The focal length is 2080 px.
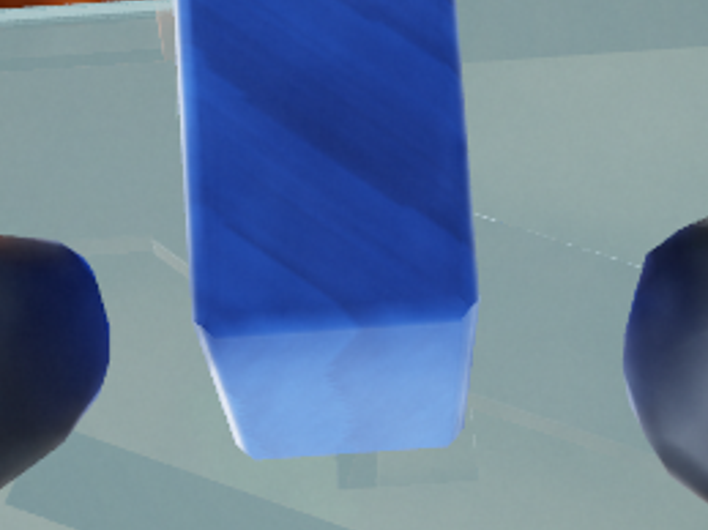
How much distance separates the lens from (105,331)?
0.103 metres

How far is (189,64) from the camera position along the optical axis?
95mm

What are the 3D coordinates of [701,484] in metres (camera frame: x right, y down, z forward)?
(0.016, 0.010, 0.095)

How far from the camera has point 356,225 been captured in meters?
0.093

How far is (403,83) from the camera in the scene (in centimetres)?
9.4

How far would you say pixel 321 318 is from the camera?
93mm

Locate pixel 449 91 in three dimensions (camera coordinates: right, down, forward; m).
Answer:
(0.004, -0.008, 0.095)

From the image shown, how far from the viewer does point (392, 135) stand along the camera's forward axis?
0.094 meters

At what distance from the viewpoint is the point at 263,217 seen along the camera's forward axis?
0.093 meters

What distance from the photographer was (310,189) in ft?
0.307

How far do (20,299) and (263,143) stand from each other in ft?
0.043

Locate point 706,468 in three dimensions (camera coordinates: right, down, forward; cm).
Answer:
(1.6, 0.9, 9.3)

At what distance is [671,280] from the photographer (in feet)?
0.313
